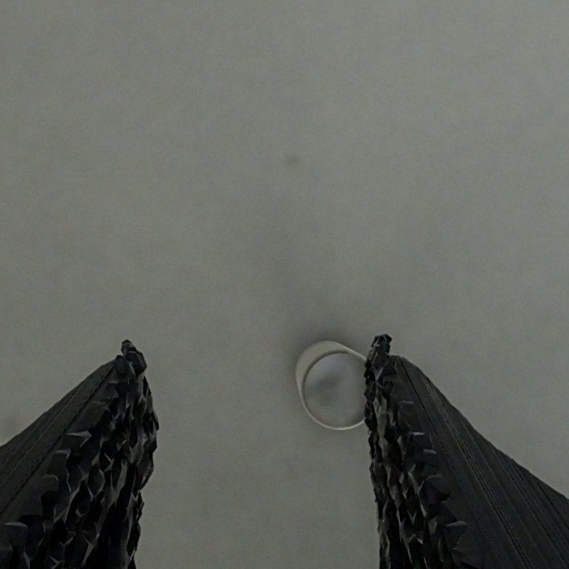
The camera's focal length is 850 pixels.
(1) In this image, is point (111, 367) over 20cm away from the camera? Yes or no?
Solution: no
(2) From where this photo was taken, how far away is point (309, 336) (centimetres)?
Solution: 22.2cm
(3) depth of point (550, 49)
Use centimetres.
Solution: 22.5cm
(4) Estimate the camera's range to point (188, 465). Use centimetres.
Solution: 22.0cm
